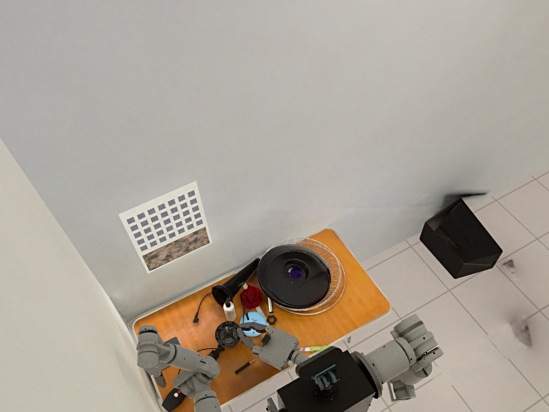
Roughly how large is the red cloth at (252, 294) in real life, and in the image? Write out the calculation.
True size ≈ 11.8 cm
Endpoints: (244, 306), (258, 288)
Size in the image = √((258 − 244)² + (306 − 288)²) = 23 px
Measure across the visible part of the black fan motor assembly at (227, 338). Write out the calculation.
True size ≈ 13.0 cm
Endpoints: (227, 321), (227, 349)
Size in the image = 349 − 321 = 28 px
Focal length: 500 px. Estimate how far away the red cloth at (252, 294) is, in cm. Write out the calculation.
Distance = focal length × true size ÷ size in the image = 500 × 11.8 ÷ 23 = 256.5 cm
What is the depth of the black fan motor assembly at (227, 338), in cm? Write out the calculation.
Distance = focal length × true size ÷ size in the image = 500 × 13.0 ÷ 28 = 232.1 cm
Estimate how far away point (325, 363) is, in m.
1.536
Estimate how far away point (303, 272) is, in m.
2.544
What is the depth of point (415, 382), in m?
1.951
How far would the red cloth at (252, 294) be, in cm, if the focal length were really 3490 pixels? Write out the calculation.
Distance = focal length × true size ÷ size in the image = 3490 × 11.8 ÷ 23 = 1790.5 cm
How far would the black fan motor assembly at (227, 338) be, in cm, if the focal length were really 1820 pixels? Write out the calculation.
Distance = focal length × true size ÷ size in the image = 1820 × 13.0 ÷ 28 = 845.0 cm
